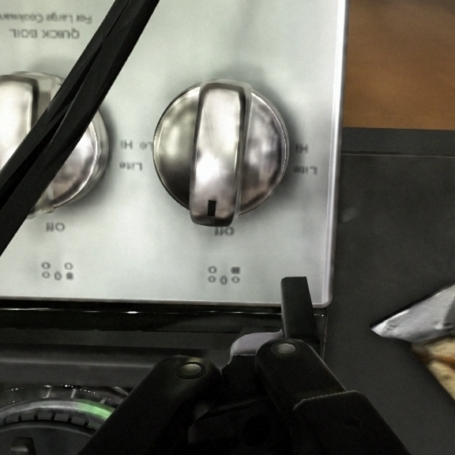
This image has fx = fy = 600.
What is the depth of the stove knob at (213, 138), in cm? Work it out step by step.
True size ≈ 5.0 cm
Edge pixels: (182, 91), (259, 206)
Size in pixels = √((259 - 182)² + (206 - 91)²) = 138 px
Depth = focal length × true size / size in pixels = 600 × 5.0 / 138 = 21.7 cm
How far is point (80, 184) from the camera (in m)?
0.226
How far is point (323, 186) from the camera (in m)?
0.239
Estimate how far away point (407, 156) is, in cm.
30.6
